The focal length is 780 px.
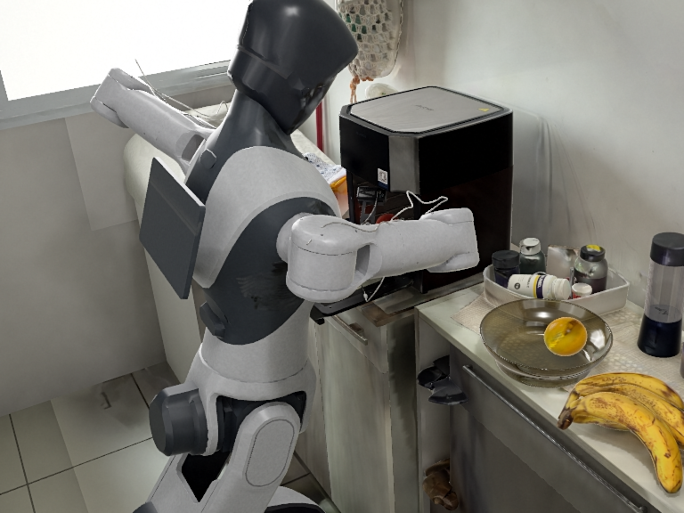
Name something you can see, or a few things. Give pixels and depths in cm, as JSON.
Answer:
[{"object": "cabinet door", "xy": [358, 469], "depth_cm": 215.1}, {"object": "clear blender bottle", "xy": [658, 338], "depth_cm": 150.8}, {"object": "orange fruit", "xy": [569, 332], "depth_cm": 149.9}]

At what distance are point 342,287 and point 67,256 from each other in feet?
6.228

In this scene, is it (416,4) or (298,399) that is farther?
(416,4)

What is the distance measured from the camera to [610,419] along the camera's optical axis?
50.13 inches

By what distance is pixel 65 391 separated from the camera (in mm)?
3090

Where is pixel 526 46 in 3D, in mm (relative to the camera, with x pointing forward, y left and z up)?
(1807, -426, 483)

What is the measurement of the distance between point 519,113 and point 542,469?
85.0 centimetres

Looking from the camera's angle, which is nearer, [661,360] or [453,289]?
[661,360]

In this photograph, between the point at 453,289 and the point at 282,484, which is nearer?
the point at 453,289

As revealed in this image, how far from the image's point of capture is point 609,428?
4.455 feet

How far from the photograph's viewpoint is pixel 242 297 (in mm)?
1421

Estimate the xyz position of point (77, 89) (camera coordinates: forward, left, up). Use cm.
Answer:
(267.0, 89.9, 56.9)

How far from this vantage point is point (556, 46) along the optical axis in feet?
5.651

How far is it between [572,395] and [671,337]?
314 mm

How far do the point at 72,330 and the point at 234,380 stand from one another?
1.697m

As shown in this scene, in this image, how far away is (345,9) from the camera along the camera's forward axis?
7.073 ft

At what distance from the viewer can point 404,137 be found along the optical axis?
65.11 inches

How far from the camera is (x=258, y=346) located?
1.495 m
